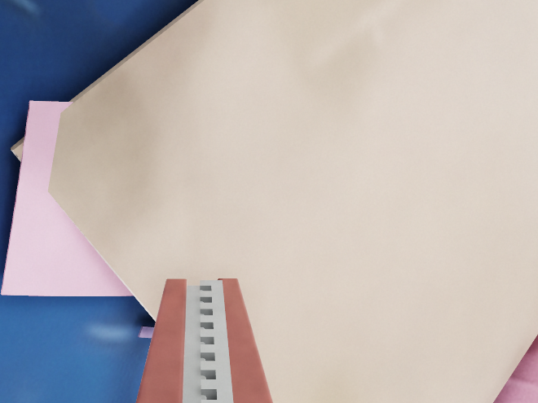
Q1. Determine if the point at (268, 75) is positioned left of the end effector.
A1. no

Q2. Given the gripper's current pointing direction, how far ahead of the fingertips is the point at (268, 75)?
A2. 1.6 inches

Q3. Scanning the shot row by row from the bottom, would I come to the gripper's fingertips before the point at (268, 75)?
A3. yes

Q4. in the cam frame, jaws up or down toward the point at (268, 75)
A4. up

